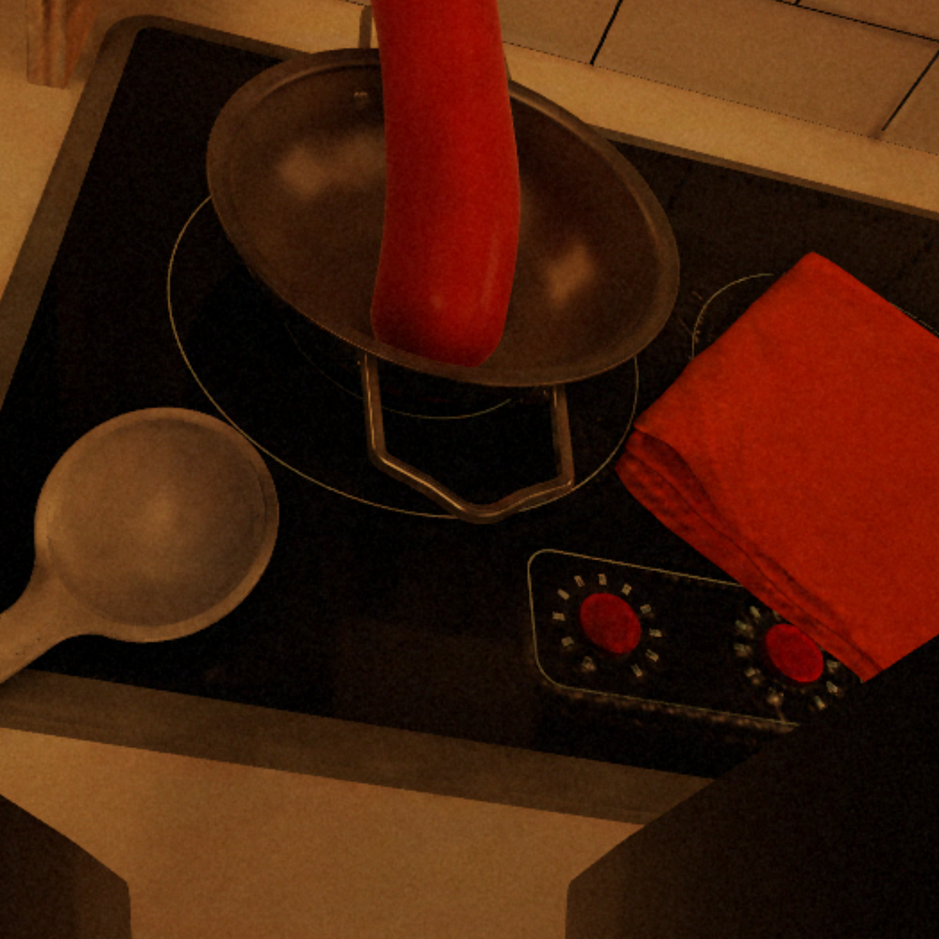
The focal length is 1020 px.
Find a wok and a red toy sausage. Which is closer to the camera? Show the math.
Wok: at (285, 185), depth ≈ 22.6 cm
Red toy sausage: at (465, 167), depth ≈ 19.6 cm
Compare the depths: 19.6 < 22.6
Answer: red toy sausage
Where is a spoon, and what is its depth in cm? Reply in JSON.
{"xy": [129, 553], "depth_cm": 17.0}
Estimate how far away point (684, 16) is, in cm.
30.4
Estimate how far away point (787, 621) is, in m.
0.199
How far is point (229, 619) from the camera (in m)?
0.171
